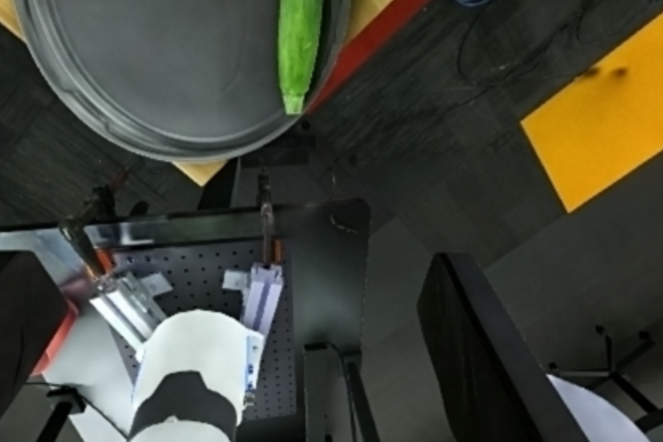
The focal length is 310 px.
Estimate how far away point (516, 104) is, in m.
1.233
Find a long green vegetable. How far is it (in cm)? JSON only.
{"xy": [297, 66], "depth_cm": 34.4}
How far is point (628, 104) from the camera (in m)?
1.286
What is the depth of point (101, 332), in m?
0.536
